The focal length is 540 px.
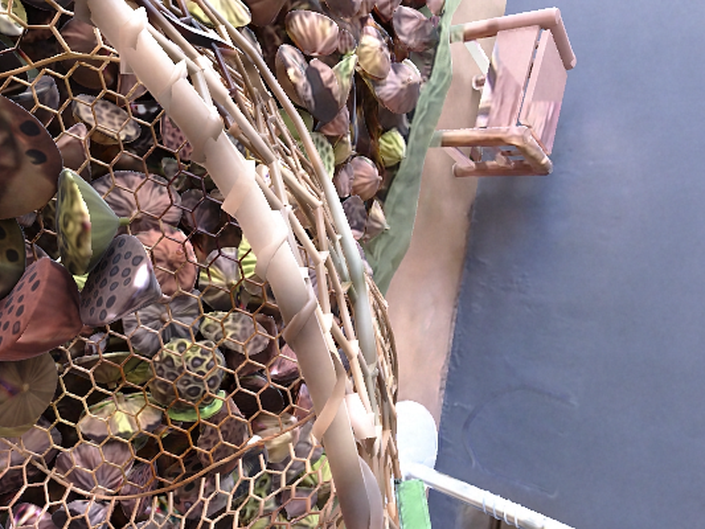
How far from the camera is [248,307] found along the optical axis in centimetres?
94.4

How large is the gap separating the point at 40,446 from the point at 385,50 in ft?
3.252

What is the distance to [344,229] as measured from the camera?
207 mm

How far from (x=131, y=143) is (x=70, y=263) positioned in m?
0.472

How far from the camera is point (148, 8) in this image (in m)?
0.129

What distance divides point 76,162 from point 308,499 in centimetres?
58.2

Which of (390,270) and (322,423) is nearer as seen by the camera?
(322,423)

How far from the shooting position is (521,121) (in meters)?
1.343

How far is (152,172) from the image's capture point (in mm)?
877

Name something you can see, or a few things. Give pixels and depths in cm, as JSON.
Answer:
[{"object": "tan mesh basket", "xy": [335, 401], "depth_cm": 8.9}]

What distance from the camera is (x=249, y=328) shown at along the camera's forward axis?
886mm

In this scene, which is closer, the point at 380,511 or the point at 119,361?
the point at 380,511

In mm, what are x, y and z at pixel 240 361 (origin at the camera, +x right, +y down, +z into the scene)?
(-190, 164, 908)

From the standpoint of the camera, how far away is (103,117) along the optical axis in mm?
815

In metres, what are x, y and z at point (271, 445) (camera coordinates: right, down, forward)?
(-0.147, 0.328, 0.976)

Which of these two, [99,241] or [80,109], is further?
[80,109]

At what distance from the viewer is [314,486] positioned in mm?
1269

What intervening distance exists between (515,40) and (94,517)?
142.7 cm
